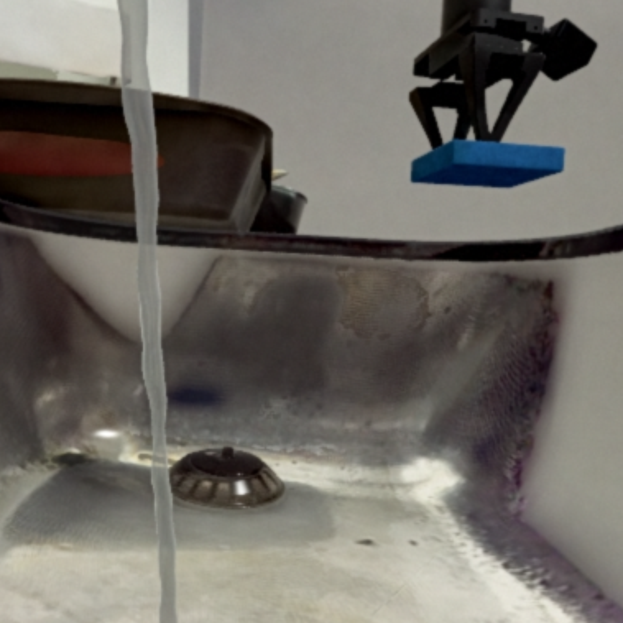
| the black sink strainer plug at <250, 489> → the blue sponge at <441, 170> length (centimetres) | 33.5 |
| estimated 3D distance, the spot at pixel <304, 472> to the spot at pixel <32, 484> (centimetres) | 18.7 |
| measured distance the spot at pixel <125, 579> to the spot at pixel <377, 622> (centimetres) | 11.1 |
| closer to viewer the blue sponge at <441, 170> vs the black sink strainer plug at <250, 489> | black sink strainer plug |
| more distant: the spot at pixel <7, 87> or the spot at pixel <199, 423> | spot at pixel <199, 423> |
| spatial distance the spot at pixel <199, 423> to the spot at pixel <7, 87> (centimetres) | 25.2 |
